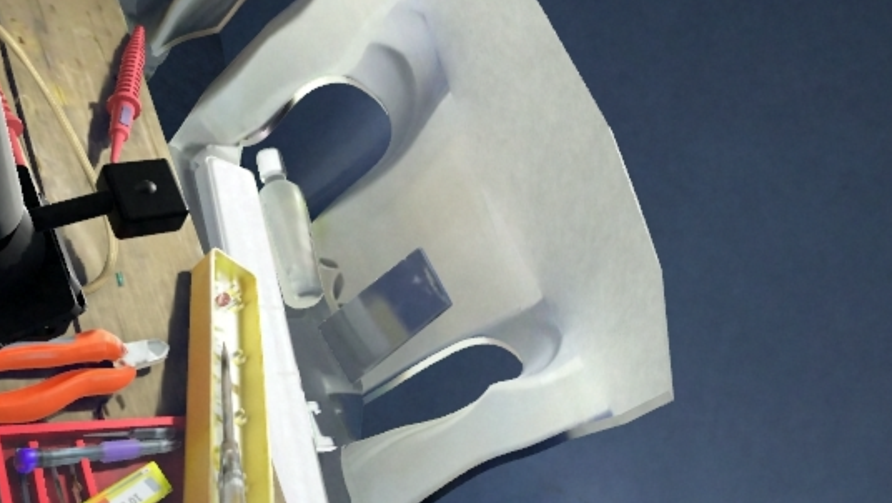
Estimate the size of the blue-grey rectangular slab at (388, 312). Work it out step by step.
True size ~ 14.1 cm
Edges: (334, 356), (437, 275)
Apparent size = sqrt((437 - 334)**2 + (356 - 275)**2) = 131 px
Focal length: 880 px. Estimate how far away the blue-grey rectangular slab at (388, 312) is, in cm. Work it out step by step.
Depth = focal length * true size / apparent size = 880 * 14.1 / 131 = 94.7 cm
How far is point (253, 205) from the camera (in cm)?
94.6
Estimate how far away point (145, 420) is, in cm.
64.8
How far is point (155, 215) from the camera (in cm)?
50.8
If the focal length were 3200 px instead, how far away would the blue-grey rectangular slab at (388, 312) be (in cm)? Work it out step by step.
Depth = focal length * true size / apparent size = 3200 * 14.1 / 131 = 344.4 cm
